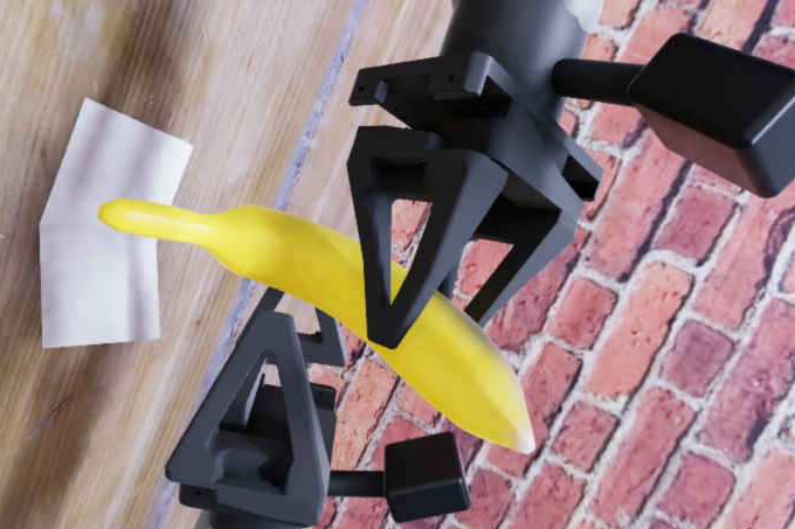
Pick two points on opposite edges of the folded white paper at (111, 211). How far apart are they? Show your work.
Real size ≈ 14.8 cm
Edges: (88, 344), (128, 116)
Size in pixels = √((128 − 88)² + (344 − 116)²) = 231 px
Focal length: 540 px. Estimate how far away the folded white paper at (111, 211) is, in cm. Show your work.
Distance = focal length × real size ÷ size in pixels = 540 × 14.8 ÷ 231 = 34.6 cm
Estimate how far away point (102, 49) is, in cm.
31.1
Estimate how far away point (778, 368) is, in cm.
63.7
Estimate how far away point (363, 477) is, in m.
0.294
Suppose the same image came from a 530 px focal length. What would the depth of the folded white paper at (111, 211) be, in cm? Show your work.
Distance = focal length × real size ÷ size in pixels = 530 × 14.8 ÷ 231 = 34.0 cm
